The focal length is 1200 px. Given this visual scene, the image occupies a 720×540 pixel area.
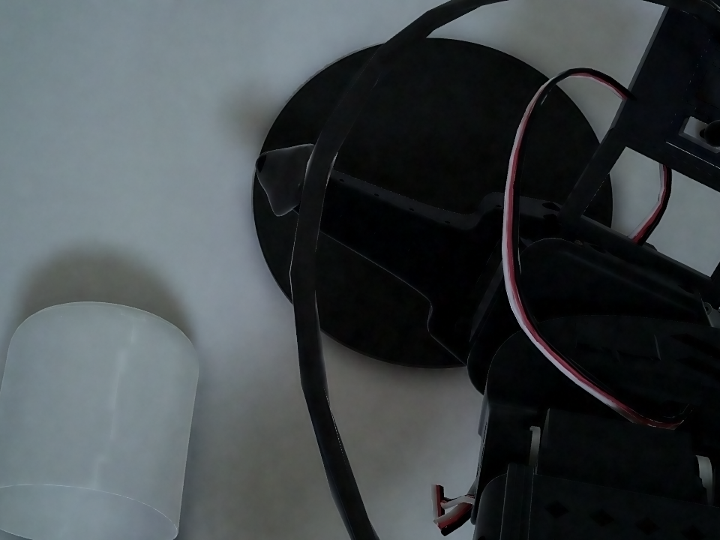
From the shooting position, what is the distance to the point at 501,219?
30.8 cm

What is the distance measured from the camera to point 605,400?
251 millimetres

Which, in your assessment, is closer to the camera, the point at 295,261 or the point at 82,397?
the point at 295,261

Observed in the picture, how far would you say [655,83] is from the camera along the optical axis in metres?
0.30

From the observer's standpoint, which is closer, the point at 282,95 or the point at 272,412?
the point at 272,412

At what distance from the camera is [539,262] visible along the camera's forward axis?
30.0cm

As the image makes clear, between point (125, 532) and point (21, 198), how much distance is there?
121 mm

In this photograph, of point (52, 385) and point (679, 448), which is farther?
point (52, 385)

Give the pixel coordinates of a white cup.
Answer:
(129, 408)

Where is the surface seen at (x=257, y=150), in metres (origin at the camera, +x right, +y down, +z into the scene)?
(-0.035, -0.041, 0.416)

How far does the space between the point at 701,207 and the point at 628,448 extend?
189 mm

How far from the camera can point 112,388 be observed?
32.5 cm

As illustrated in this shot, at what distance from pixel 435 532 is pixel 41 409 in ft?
0.41

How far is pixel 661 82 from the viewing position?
30.0cm

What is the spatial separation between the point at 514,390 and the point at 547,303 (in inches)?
1.73

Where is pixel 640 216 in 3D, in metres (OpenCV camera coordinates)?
(0.095, -0.018, 0.405)

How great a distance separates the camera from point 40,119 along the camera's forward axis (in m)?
0.42

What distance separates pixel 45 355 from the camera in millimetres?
330
